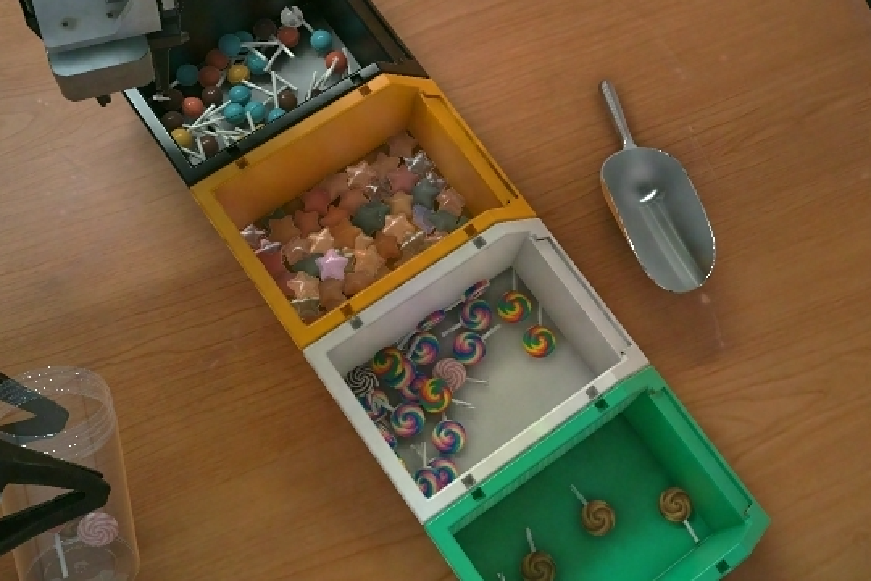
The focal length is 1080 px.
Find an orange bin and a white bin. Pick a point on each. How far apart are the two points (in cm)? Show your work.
Orange bin: pixel (266, 183), depth ≈ 67.9 cm
White bin: pixel (520, 404), depth ≈ 69.7 cm
Offset in the image plane ≈ 21.3 cm
Depth offset = 69.7 − 67.9 = 1.8 cm
Total distance = √(offset in the image plane² + depth offset²) = √(21.3² + 1.8²) = 21.4 cm
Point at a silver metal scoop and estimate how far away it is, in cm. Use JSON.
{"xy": [687, 247], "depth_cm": 71.1}
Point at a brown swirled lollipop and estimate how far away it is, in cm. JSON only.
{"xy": [595, 518], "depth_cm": 67.4}
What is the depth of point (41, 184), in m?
0.715
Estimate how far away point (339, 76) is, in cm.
75.4
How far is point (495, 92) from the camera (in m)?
0.769
